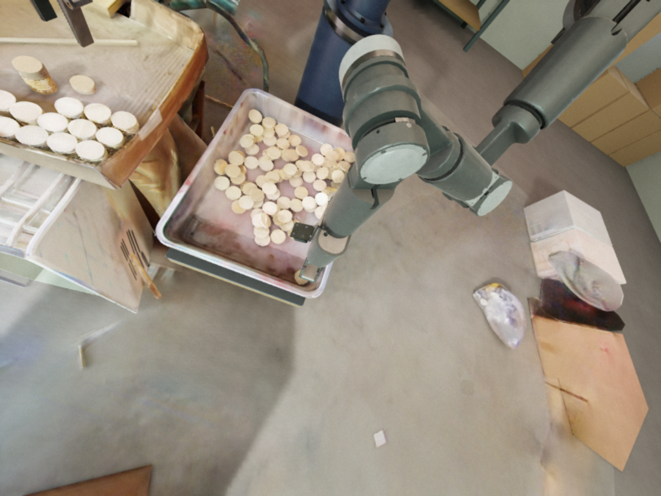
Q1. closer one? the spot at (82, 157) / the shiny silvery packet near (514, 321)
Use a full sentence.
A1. The spot at (82, 157) and the shiny silvery packet near (514, 321) differ in depth, and the closer of them is the spot at (82, 157).

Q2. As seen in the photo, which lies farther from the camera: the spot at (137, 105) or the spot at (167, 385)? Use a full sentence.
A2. From the camera's viewpoint, the farther of the spot at (137, 105) and the spot at (167, 385) is the spot at (167, 385).

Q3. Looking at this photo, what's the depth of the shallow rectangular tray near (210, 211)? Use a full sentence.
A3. The distance from the camera to the shallow rectangular tray near (210, 211) is 54.9 cm.

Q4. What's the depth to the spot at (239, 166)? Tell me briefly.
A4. The scene depth at the spot at (239, 166) is 59.3 cm.

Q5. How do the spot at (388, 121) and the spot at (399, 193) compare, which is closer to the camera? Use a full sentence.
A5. For the spot at (388, 121) versus the spot at (399, 193), closer to the camera is the spot at (388, 121).

